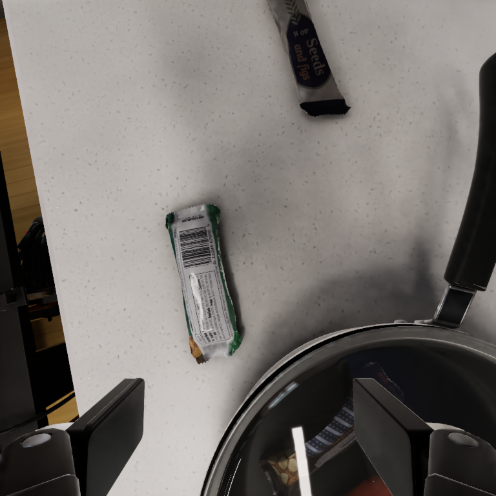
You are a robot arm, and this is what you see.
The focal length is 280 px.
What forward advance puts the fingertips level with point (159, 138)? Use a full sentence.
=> Along the gripper's pointing direction, point (159, 138) lies ahead of the fingertips by 14.1 centimetres.
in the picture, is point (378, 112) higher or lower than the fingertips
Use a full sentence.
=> In the picture, point (378, 112) appears higher than the fingertips.
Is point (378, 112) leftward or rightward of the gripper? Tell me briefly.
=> Measured against the claw, point (378, 112) lies right.
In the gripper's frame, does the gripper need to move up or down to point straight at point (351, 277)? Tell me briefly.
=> Go up.
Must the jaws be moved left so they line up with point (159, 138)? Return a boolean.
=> true
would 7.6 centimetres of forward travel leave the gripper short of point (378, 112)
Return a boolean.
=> true
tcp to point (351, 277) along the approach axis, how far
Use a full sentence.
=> The forward distance from the fingertips along the gripper's pointing direction to point (351, 277) is 13.7 centimetres.
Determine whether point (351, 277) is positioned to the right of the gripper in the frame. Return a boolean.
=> true
